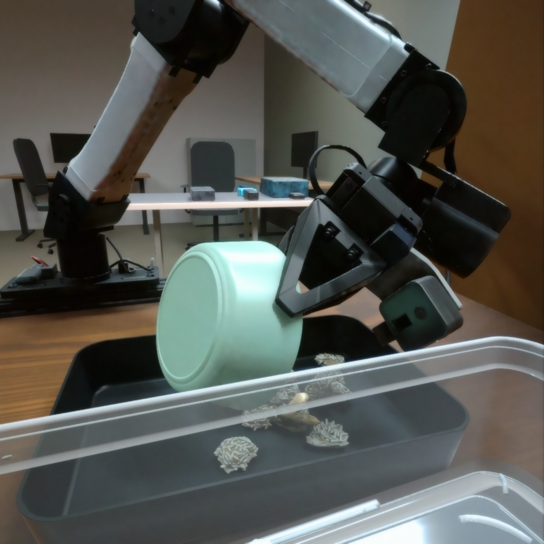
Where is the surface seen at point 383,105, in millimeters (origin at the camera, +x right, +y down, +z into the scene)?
(87, -131, 295)

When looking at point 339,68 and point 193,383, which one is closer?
point 193,383

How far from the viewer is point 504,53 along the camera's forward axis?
506 millimetres

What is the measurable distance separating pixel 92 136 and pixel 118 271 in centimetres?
20.6

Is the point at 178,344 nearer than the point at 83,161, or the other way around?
the point at 178,344

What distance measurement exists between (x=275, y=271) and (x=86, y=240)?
14.77 inches

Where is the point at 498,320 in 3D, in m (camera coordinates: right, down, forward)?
(0.305, 0.065, 0.506)

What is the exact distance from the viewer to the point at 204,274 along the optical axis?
0.756ft

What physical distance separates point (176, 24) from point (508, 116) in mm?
438

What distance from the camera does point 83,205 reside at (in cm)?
45.7

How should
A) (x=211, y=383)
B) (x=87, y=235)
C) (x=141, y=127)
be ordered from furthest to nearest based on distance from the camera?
(x=87, y=235) → (x=141, y=127) → (x=211, y=383)

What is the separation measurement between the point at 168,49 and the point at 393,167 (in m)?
0.240

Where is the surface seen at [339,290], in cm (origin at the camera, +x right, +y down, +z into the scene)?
(4.2, 1.1, 23.4)

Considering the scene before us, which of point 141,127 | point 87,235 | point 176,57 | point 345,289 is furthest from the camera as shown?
point 87,235

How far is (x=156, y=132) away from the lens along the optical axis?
43.4 centimetres

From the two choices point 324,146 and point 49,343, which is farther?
point 49,343

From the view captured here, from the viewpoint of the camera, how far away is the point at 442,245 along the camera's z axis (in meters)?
0.309

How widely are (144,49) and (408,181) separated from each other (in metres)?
0.286

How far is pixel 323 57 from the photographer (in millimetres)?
311

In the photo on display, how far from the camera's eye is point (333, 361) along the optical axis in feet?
1.245

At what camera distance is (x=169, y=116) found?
43.2 centimetres

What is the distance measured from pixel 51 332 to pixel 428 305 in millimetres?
429

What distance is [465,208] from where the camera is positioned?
30.4cm
